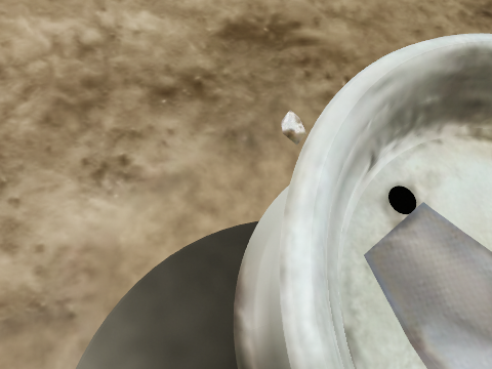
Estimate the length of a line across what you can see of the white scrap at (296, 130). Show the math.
Physical span ~ 3.2 cm
Opposite edges: (283, 119), (304, 136)
Apparent span = sqrt((304 - 283)**2 + (136 - 119)**2) = 27 px
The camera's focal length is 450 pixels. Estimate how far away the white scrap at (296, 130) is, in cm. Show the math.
Distance = focal length * physical span / apparent span = 450 * 3.2 / 27 = 53.3 cm
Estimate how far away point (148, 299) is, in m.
0.201
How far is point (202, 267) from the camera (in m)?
0.212
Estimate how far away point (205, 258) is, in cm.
21.4
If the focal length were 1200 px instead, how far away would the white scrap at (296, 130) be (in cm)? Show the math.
Distance = focal length * physical span / apparent span = 1200 * 3.2 / 27 = 142.2 cm
